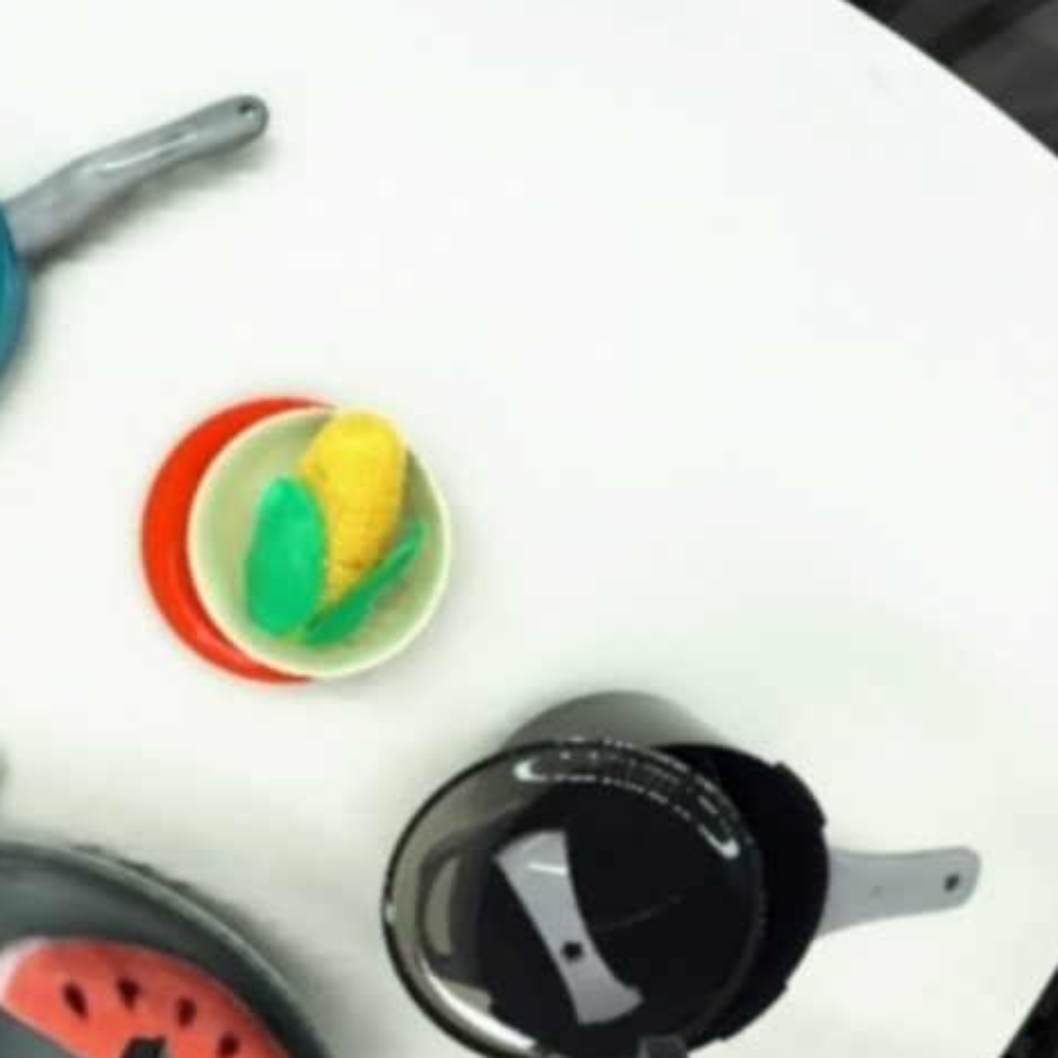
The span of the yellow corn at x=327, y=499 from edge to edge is 0.047 m.
